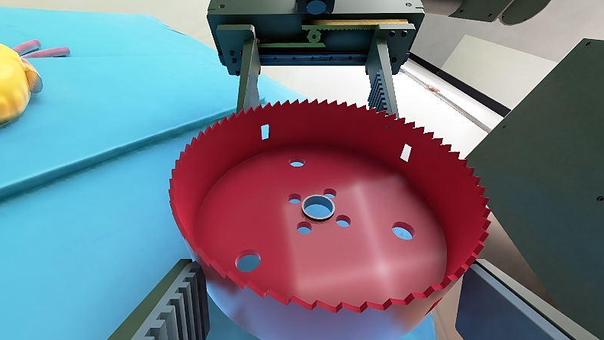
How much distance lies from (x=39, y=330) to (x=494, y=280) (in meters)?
0.165

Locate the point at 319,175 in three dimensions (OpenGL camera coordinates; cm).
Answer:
(1.0, -0.3, -13.9)

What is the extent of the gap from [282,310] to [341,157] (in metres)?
0.107

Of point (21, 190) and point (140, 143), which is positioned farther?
point (140, 143)

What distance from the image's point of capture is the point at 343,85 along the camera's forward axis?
2.387ft

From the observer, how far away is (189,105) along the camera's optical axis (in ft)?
0.837

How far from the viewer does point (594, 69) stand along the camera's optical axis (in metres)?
0.260

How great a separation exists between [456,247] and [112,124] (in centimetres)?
23.7

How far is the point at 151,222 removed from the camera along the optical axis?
0.495 feet

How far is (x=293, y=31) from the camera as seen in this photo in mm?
184

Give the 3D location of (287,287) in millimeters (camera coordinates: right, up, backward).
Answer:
(-6, -42, -89)

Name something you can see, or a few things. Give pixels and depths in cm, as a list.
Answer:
- long blue strip (100,127): 18.2 cm
- red round hole saw (253,182): 13.2 cm

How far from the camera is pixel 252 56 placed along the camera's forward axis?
0.166 m

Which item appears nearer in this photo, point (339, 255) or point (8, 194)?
point (339, 255)

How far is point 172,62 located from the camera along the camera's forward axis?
31.8 cm

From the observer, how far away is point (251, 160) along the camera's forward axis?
0.485 feet

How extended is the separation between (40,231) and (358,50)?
0.232 m

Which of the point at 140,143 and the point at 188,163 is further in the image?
the point at 140,143
